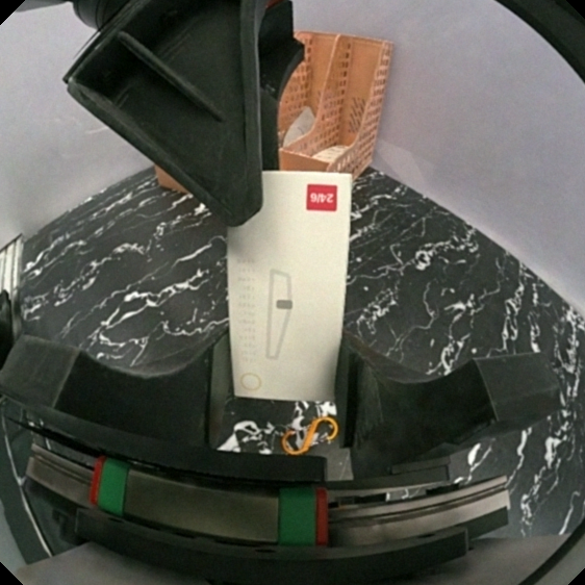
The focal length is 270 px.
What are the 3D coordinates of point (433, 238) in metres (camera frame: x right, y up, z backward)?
(0.225, 0.086, -0.394)

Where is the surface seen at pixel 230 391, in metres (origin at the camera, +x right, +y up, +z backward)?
(-0.059, -0.094, -0.244)

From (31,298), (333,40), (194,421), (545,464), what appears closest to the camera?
(194,421)

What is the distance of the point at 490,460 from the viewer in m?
0.192

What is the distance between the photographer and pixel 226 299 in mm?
311

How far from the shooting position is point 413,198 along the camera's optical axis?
1.529 feet

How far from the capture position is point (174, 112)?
0.070 meters

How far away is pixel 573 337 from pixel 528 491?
0.276m

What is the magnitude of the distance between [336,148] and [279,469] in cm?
56.0

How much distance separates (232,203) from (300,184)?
0.038 metres

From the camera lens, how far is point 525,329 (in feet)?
0.952

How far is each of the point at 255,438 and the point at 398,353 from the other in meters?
0.168

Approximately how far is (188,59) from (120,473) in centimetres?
10.7

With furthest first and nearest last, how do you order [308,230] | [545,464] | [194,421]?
[545,464]
[308,230]
[194,421]

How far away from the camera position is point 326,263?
0.116 m

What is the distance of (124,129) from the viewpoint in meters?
0.063

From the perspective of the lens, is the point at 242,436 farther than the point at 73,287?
No

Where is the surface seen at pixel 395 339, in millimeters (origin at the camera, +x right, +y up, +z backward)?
(112, -52, -283)

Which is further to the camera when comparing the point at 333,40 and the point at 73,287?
the point at 333,40

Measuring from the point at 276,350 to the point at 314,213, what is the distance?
0.212 feet

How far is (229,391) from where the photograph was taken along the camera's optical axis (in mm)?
244

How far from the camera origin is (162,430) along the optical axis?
6.5 centimetres

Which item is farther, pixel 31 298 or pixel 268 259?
pixel 31 298
